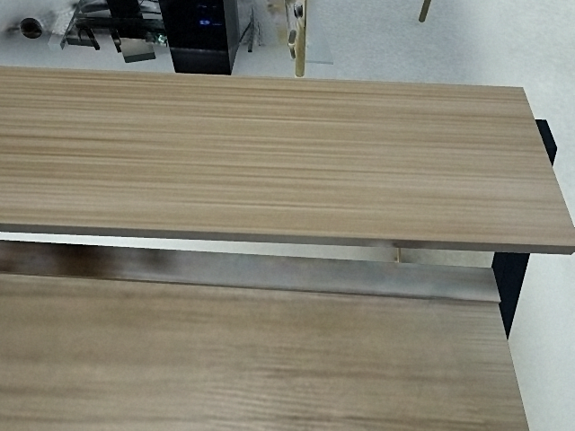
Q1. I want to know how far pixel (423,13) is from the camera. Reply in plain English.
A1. About 5.8 ft.

